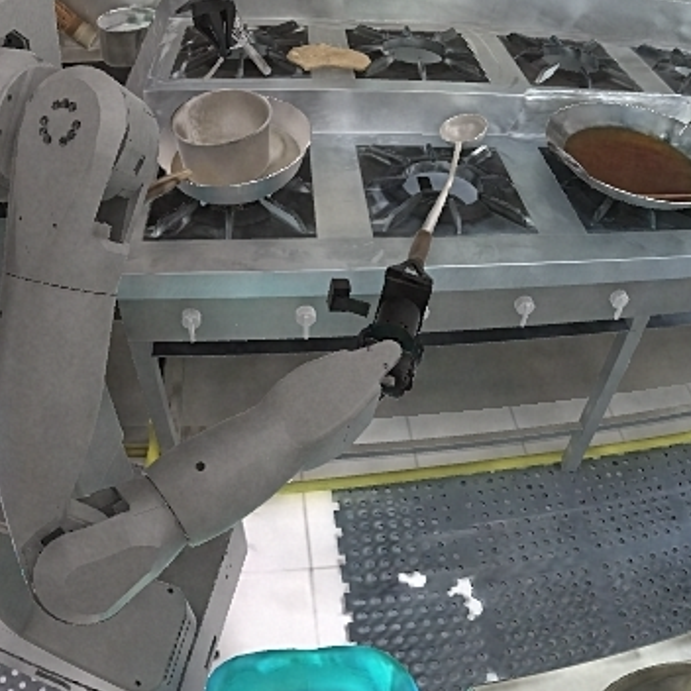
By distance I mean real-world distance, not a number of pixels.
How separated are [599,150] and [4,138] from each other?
3.712 ft

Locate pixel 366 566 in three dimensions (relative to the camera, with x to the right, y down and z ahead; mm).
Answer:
(36, 521, 1555)

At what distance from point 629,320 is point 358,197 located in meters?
0.618

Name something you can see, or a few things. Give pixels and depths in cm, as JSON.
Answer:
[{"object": "rubber floor mat", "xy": [523, 570], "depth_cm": 154.5}]

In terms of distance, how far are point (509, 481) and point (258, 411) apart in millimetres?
1131

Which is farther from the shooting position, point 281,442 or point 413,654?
point 413,654

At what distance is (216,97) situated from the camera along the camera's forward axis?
116.8cm

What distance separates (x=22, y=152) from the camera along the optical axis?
553 mm

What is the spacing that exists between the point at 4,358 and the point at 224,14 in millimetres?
687

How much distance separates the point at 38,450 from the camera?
0.574m

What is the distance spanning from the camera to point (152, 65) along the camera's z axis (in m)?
1.355

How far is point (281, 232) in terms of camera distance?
115.1 cm

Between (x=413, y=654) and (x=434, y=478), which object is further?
(x=434, y=478)

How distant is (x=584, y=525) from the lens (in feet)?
5.331

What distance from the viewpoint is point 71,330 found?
572 millimetres

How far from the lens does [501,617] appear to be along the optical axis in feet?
4.802

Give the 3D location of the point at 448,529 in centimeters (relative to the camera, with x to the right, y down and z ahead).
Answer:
(24.0, 45.5, 162.5)

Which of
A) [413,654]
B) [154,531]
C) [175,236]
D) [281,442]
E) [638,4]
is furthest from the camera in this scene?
[638,4]
